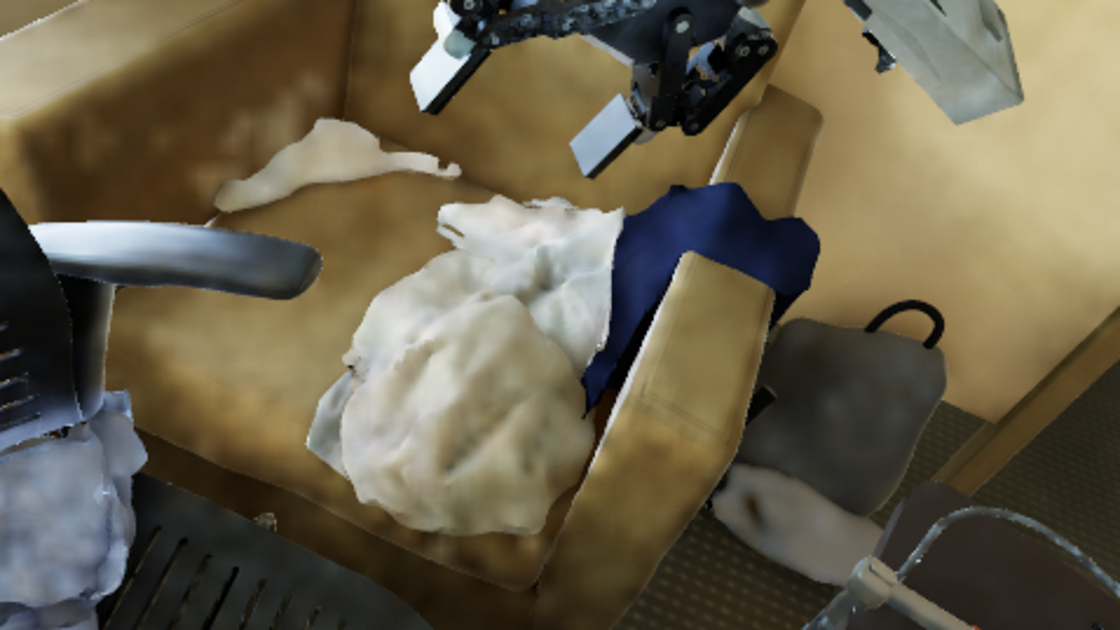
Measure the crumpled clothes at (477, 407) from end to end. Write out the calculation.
Actual size ≈ 27.5 cm
Edges: (351, 340), (583, 463)
Size in the image = sqrt((583 - 351)^2 + (463 - 340)^2) = 263 px
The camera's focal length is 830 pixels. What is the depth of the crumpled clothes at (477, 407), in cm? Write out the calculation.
Distance = focal length * actual size / size in the image = 830 * 27.5 / 263 = 86.8 cm
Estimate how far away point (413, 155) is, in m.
1.213
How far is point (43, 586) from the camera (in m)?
0.598
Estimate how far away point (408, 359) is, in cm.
80.5
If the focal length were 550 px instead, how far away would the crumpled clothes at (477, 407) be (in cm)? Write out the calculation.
Distance = focal length * actual size / size in the image = 550 * 27.5 / 263 = 57.5 cm
